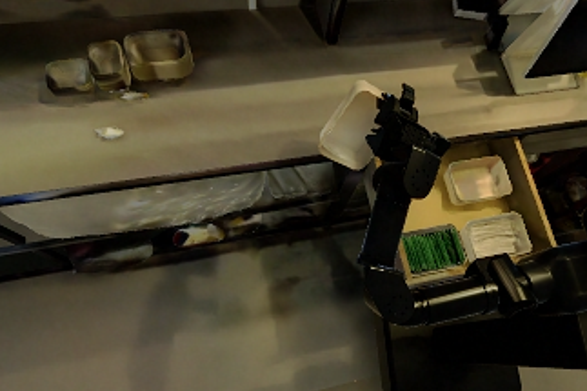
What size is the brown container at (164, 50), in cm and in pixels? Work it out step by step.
Physical size ≈ 17.7 cm
Edge pixels: (125, 55), (190, 55)
Size in the image = 190 − 125 = 65 px
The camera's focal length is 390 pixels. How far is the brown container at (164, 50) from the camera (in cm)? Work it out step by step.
Distance from the camera = focal length × physical size ÷ size in the image = 390 × 17.7 ÷ 65 = 106.2 cm
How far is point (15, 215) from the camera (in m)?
1.164
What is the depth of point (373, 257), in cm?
80.9
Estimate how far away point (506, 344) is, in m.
1.168
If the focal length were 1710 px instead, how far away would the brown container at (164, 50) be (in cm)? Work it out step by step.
Distance from the camera = focal length × physical size ÷ size in the image = 1710 × 17.7 ÷ 65 = 465.6 cm
